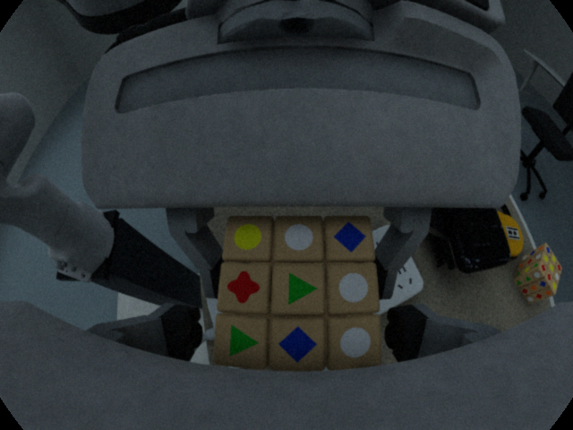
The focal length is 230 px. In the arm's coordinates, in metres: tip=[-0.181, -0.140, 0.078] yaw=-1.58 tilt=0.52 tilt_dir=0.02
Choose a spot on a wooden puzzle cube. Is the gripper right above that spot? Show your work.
Wooden puzzle cube: at (536, 275)
Where the gripper would land: (295, 328)
Error right in the picture ~ 0.324 m
Error up in the picture ~ 0.013 m
Picture right, in the arm's axes = (cos(yaw), sin(yaw)) = (cos(-1.58), sin(-1.58)) = (-0.009, -1.000)
Picture up, in the arm's axes = (-sin(yaw), cos(yaw)) = (1.000, -0.009)
Move = error right * picture right + error up * picture up = 0.324 * (-0.009, -1.000) + 0.013 * (1.000, -0.009) = (0.010, -0.324) m
Target = tip + move = (-0.181, -0.140) + (0.010, -0.324) = (-0.171, -0.464) m
Length of the move = sqrt(0.010**2 + (-0.324)**2) = 0.324 m
Lined up (within 0.02 m)? 0.324 >= 0.02, so no
